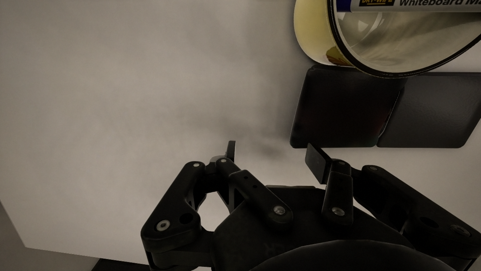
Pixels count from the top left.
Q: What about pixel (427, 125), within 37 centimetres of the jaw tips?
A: Yes.
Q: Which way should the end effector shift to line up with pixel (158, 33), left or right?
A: Left.
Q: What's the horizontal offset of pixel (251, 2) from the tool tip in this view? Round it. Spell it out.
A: Left two centimetres.
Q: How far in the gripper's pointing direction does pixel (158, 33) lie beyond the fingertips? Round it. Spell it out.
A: Four centimetres.
